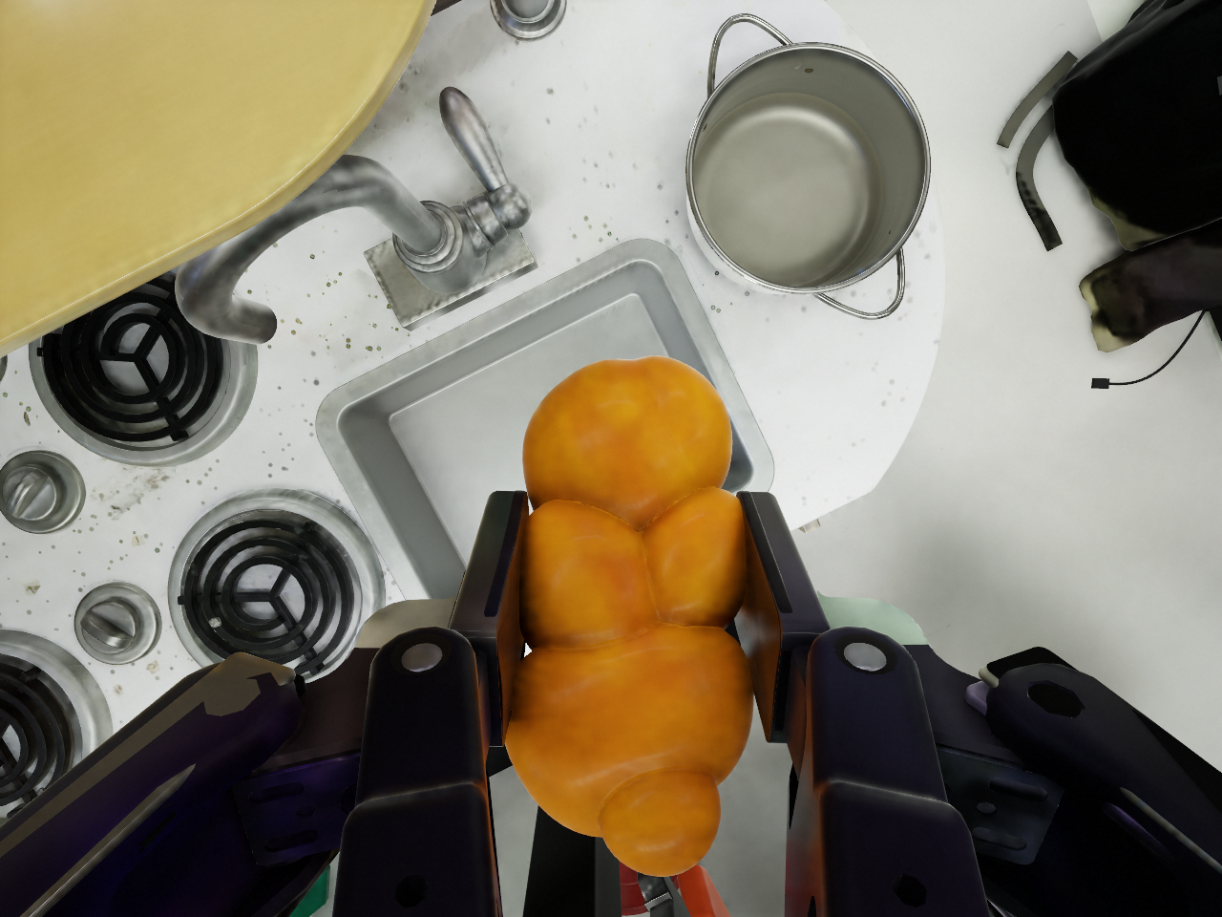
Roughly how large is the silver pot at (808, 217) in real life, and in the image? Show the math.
Real size ≈ 13.3 cm
Opposite edges: (777, 294), (838, 45)
Size in the image = √((838 - 777)² + (294 - 45)²) = 256 px
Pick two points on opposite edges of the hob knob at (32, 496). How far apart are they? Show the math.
Real size ≈ 3.5 cm
Opposite edges: (32, 464), (32, 520)
Size in the image = 520 - 464 = 56 px
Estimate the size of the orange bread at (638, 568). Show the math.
Real size ≈ 7.8 cm
Opposite edges: (621, 861), (651, 355)
Size in the image = √((651 - 621)² + (861 - 355)²) = 507 px
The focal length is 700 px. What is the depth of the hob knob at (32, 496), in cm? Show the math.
Depth = focal length × real size / size in the image = 700 × 3.5 / 56 = 43.8 cm
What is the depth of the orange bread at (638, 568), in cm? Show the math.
Depth = focal length × real size / size in the image = 700 × 7.8 / 507 = 10.8 cm
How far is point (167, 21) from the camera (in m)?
0.191
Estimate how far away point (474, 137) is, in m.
0.375
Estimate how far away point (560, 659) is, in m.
0.104
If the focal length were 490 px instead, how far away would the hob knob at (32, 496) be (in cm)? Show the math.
Depth = focal length × real size / size in the image = 490 × 3.5 / 56 = 30.6 cm
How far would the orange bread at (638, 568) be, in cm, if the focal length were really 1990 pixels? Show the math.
Depth = focal length × real size / size in the image = 1990 × 7.8 / 507 = 30.6 cm
